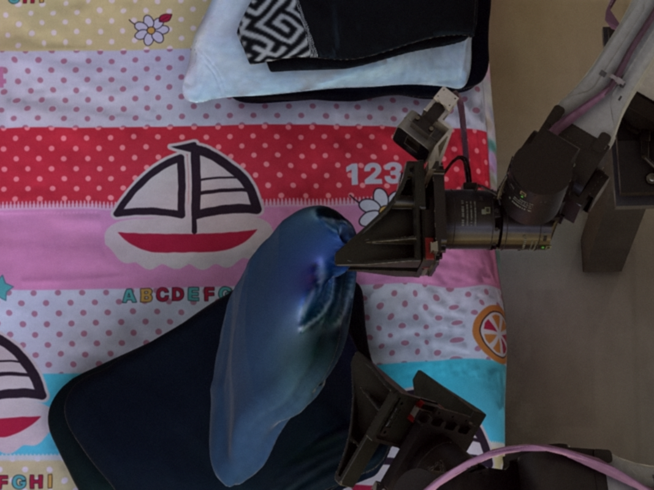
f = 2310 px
The Euclidean distance from the point at x=2, y=271 to the folded blue jeans near x=288, y=283 measures 57 cm.
For the point at x=520, y=253 versus the folded blue jeans near x=288, y=283, the deeper object is the point at x=520, y=253.
Out of the point at x=513, y=265 and the point at x=396, y=286, the one further from the camera is the point at x=513, y=265.
The estimated distance from the point at x=396, y=286 to the point at x=619, y=104 is 50 cm.
The camera is separated from the point at x=619, y=104 by 223 cm.
Measured point to point, the point at x=129, y=334 and the point at x=520, y=253 are 75 cm apart.
A straight line from the point at x=513, y=265 to the point at x=258, y=180 would be 61 cm long.
The point at x=258, y=180 appears at a camera distance of 270 cm.
